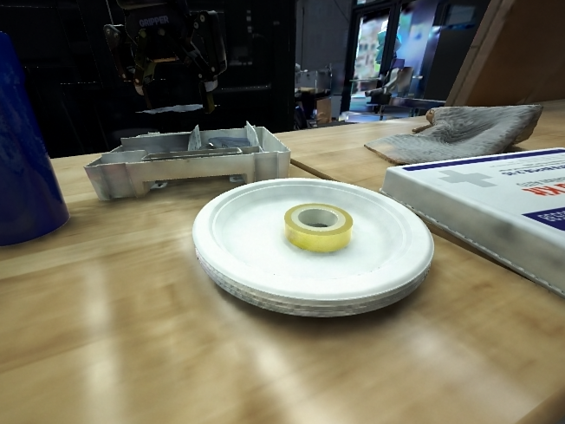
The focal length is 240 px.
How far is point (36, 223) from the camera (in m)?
0.20
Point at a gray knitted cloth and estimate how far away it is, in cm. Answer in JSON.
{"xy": [492, 137], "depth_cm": 33.4}
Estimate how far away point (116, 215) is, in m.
0.24
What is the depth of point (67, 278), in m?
0.16
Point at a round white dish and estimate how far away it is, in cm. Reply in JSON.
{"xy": [234, 248], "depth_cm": 16.1}
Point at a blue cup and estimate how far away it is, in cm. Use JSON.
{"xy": [16, 185], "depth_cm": 18.5}
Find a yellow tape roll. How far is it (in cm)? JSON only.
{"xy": [340, 217], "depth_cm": 16.3}
